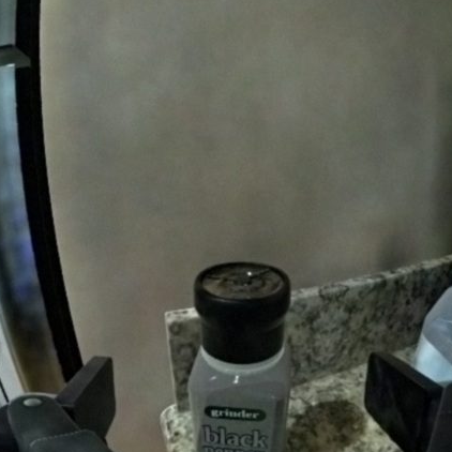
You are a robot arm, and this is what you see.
In the image from the wrist camera, what shift lines the gripper up on the spice grinder near (250, 400) in centimetres?

right 1.0 / down 3.5

Gripper-frame vertical error to the spot at pixel (210, 223) in centimetres?

up 6.4

what correction lines the end effector up with the spot at pixel (245, 66)? horizontal and vertical
Answer in centimetres.

right 1.6 / up 18.2

lateral delta fingertips to the spot at pixel (210, 223)
Answer in centimetres.

left 1.0

